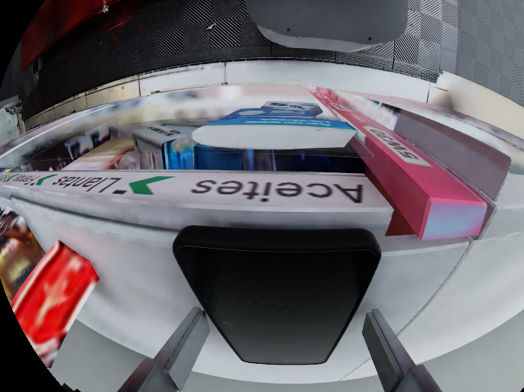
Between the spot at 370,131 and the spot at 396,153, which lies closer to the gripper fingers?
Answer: the spot at 396,153
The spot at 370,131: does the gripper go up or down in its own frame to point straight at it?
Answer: up
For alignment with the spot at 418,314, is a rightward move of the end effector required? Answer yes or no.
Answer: yes
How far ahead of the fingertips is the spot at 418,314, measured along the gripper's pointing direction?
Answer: approximately 0.9 in
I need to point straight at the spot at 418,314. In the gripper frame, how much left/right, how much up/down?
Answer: right 4.1 in and down 1.0 in
